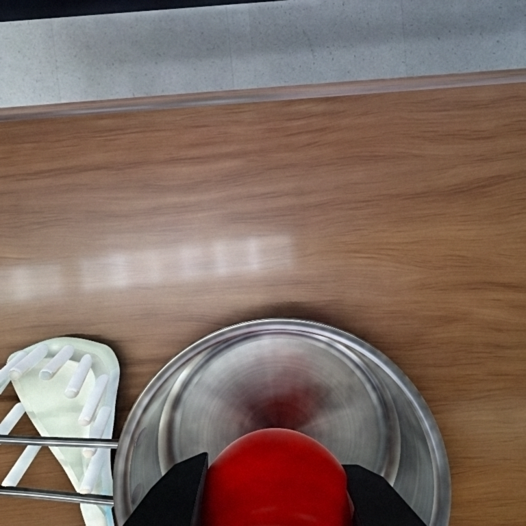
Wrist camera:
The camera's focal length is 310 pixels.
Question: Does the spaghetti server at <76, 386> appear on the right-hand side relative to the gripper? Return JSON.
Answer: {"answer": false}

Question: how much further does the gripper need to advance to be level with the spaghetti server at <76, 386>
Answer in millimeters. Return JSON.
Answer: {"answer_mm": 6}

